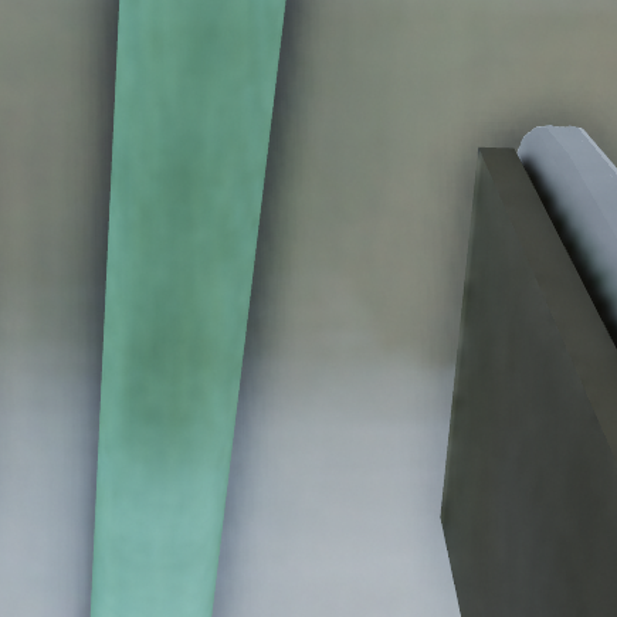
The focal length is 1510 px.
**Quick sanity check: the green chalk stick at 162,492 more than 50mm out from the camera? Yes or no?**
Yes.

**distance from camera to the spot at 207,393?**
102mm.

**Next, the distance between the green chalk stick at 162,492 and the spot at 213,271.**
17mm.

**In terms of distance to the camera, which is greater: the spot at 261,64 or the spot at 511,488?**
The spot at 261,64.

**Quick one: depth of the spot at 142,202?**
97mm.

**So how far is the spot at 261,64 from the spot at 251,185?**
8mm.

